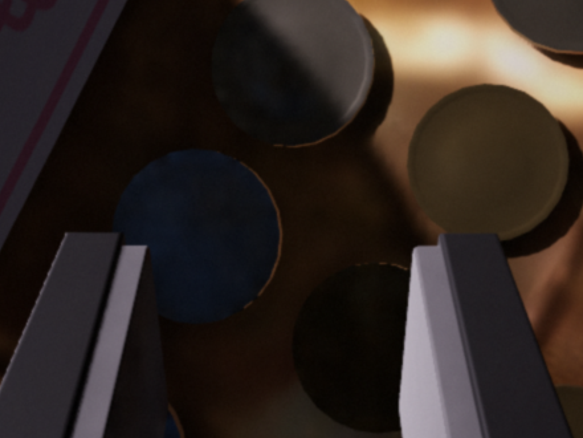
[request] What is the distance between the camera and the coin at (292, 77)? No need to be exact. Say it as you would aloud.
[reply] Thirteen centimetres
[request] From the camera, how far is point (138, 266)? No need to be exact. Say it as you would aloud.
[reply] Ten centimetres
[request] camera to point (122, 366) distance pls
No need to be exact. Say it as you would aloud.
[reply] Nine centimetres
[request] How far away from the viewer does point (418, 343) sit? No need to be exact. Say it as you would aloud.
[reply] Ten centimetres
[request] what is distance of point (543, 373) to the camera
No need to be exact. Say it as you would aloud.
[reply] Eight centimetres
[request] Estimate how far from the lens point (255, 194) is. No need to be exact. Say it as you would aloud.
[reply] Thirteen centimetres
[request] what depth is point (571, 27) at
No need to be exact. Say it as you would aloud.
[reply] Thirteen centimetres
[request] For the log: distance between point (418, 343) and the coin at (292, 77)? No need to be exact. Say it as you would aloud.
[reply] Five centimetres
